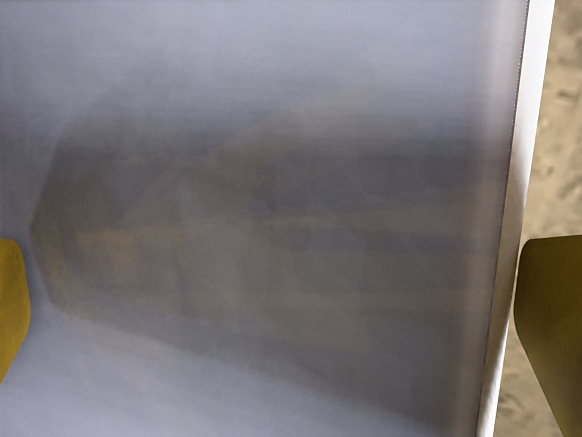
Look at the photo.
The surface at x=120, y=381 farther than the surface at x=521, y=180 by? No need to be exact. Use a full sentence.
The surface at x=120, y=381 sits deeper in the scene than the surface at x=521, y=180, by 2 centimetres.

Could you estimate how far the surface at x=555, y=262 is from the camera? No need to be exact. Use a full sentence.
The surface at x=555, y=262 lies at roughly 8 centimetres from the camera.

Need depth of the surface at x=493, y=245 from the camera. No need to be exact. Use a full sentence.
The surface at x=493, y=245 lies at roughly 6 centimetres from the camera.

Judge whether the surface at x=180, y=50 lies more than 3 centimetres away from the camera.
Yes

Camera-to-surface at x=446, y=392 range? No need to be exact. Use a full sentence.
The surface at x=446, y=392 lies at roughly 7 centimetres from the camera.

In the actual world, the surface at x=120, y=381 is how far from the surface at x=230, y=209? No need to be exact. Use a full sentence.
distance from the surface at x=120, y=381 to the surface at x=230, y=209 is roughly 4 centimetres

